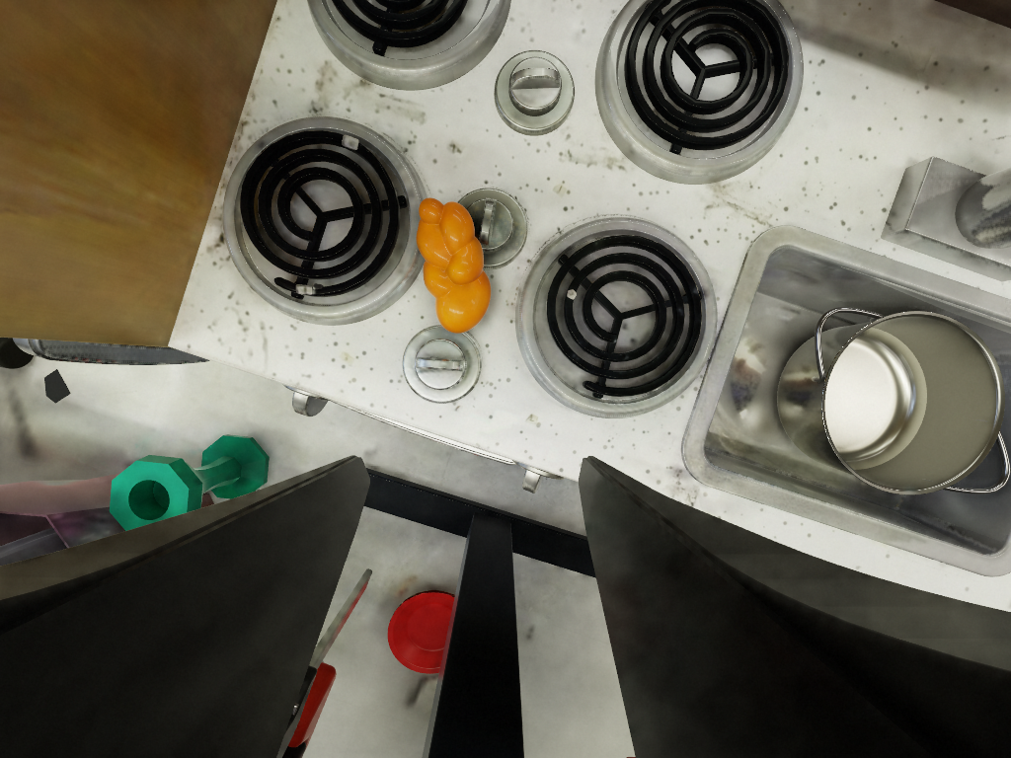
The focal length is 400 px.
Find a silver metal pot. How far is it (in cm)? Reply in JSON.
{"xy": [885, 413], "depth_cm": 34.2}
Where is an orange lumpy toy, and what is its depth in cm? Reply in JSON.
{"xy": [455, 239], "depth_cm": 23.9}
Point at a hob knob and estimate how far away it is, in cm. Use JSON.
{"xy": [539, 91], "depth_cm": 25.7}
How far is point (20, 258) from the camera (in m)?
0.179
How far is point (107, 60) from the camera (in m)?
0.186
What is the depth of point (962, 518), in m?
0.306
